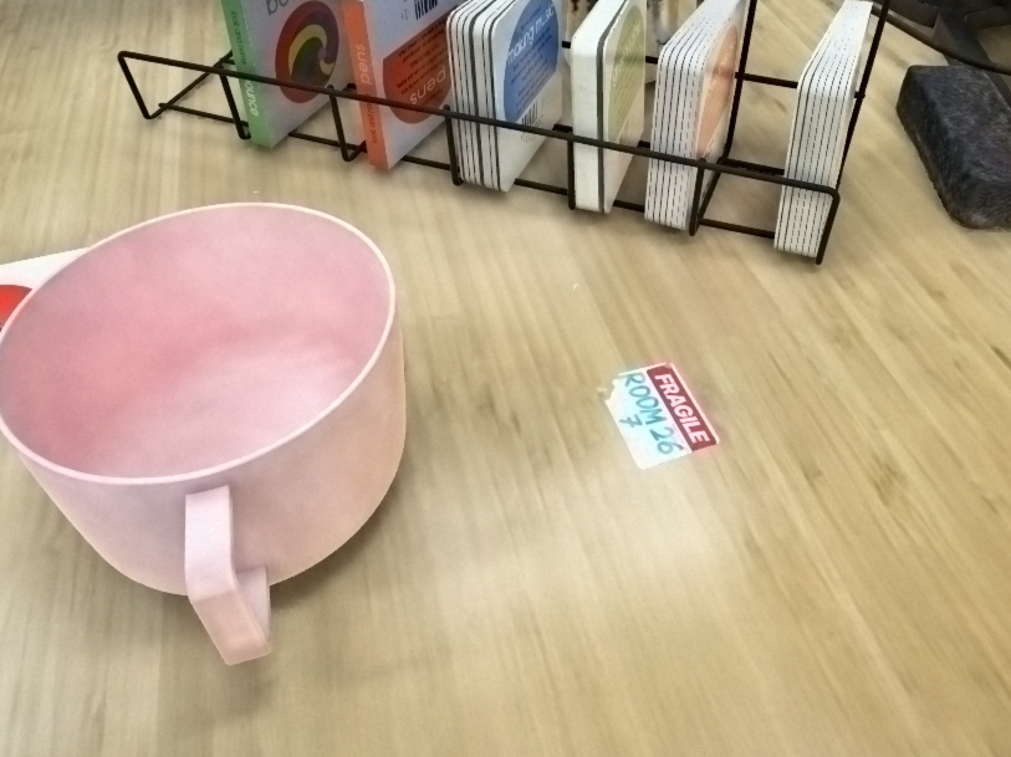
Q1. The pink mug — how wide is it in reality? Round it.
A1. ~14 cm

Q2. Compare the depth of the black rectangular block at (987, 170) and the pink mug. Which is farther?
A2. the black rectangular block

